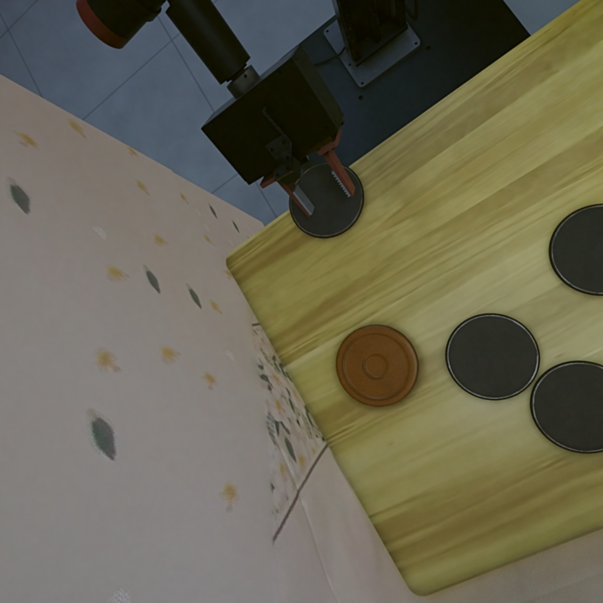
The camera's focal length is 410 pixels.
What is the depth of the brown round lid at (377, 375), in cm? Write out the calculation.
Physical span ≈ 11.1 cm
Edge pixels: (377, 324), (377, 406)
Span in pixels = 406 - 324 = 82 px
Distance = focal length · physical span / span in pixels = 410 · 11.1 / 82 = 55.5 cm
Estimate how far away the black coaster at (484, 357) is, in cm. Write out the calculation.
Physical span ≈ 11.1 cm
Edge pixels: (492, 313), (492, 400)
Span in pixels = 400 - 313 = 87 px
Distance = focal length · physical span / span in pixels = 410 · 11.1 / 87 = 52.3 cm
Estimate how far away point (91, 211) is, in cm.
40.4
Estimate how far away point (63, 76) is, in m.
1.69
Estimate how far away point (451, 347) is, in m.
0.54
